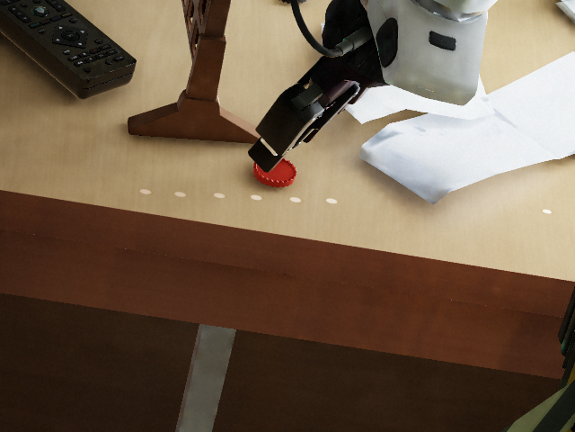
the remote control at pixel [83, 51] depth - 1.64 meters
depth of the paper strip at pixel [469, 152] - 1.65 meters
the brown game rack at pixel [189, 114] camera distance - 1.61 meters
